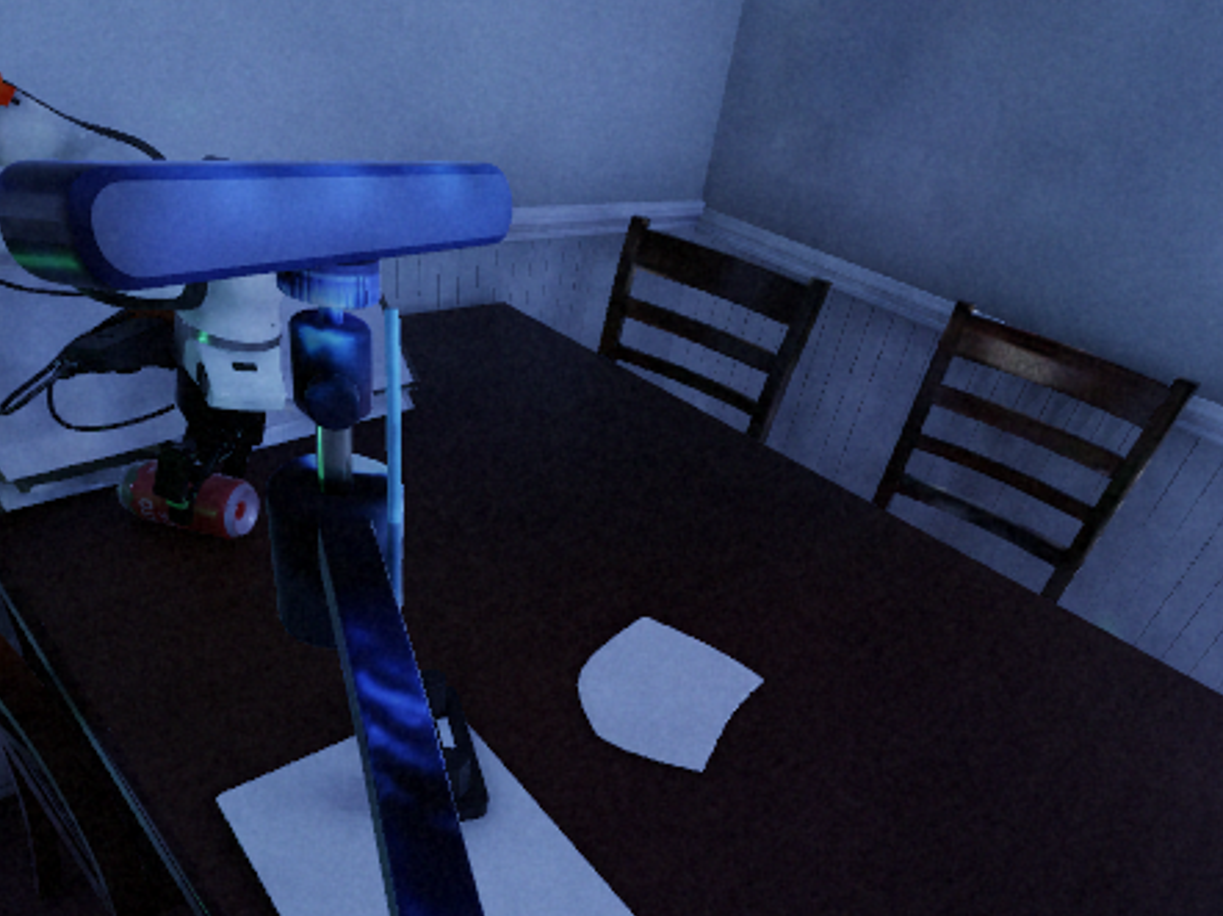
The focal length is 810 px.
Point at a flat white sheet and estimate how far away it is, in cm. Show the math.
Pixel: (657, 695)
Edge pixels: (593, 656), (721, 729)
Apparent span = sqrt((721 - 593)**2 + (729 - 656)**2) = 147 px
Actual span ~ 14.8 cm
Distance from the camera = focal length * actual span / apparent span = 810 * 14.8 / 147 = 81.6 cm
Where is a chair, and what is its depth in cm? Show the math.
Pixel: (1099, 377)
Edge pixels: (918, 388), (1128, 493)
Apparent span = sqrt((1128 - 918)**2 + (493 - 388)**2) = 235 px
Actual span ~ 40.4 cm
Distance from the camera = focal length * actual span / apparent span = 810 * 40.4 / 235 = 139.3 cm
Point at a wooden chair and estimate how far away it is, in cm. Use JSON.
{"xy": [53, 773], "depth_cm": 73.7}
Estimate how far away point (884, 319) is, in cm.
172.1
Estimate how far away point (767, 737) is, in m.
0.774
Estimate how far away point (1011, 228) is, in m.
1.500
